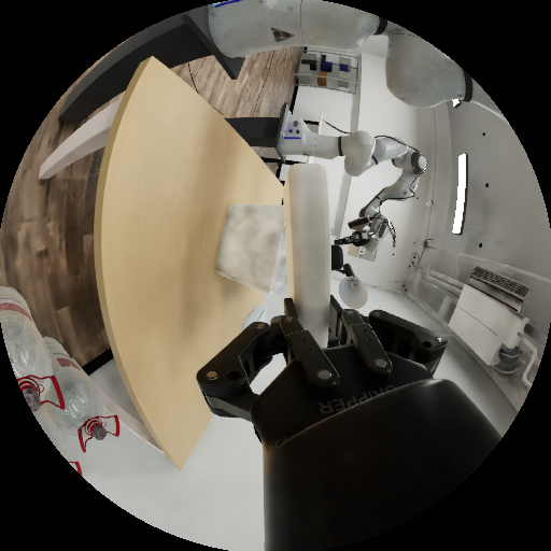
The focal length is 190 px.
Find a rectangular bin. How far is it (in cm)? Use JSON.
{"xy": [253, 230], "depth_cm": 43.7}
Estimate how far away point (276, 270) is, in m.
0.724
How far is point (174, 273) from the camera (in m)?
0.312
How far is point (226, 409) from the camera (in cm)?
7.0
